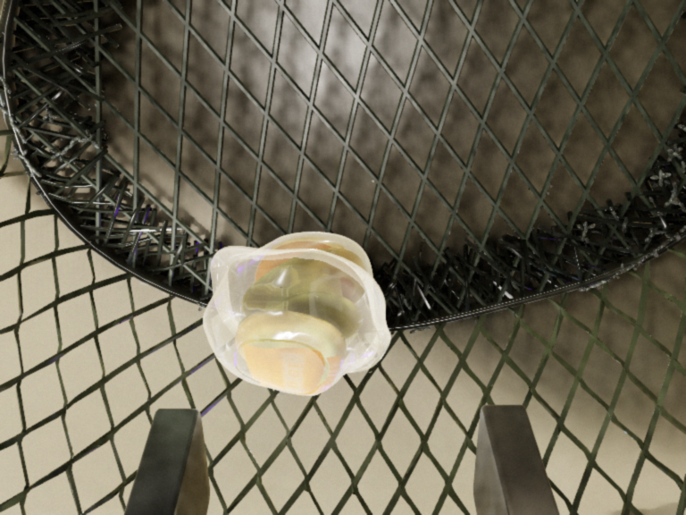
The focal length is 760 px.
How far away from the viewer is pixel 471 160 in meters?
0.157

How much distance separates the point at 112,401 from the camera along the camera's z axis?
0.705 feet

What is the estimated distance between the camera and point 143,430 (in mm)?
222

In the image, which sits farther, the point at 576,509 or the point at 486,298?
the point at 486,298

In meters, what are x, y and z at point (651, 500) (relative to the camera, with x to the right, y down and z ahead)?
(0.094, 0.074, 0.231)

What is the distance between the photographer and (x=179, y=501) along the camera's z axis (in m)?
0.110

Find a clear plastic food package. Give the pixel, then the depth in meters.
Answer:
(331, 315), 0.153 meters

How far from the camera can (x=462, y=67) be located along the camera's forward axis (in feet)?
0.475

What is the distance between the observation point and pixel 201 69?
0.496 ft

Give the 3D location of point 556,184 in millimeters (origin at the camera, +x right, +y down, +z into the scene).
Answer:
(46, -16, 164)

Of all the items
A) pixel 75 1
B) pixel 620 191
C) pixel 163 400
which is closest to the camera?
pixel 75 1

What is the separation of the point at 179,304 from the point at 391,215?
0.060 metres

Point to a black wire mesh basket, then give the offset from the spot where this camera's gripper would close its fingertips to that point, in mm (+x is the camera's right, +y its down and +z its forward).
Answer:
(673, 237), offset (72, -37, 29)

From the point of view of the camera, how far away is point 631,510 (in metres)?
0.144

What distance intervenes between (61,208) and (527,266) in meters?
0.106

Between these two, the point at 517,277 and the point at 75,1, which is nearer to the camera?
the point at 75,1

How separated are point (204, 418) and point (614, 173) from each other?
130 mm

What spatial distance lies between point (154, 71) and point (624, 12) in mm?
90

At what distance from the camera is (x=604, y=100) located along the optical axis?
0.495 ft
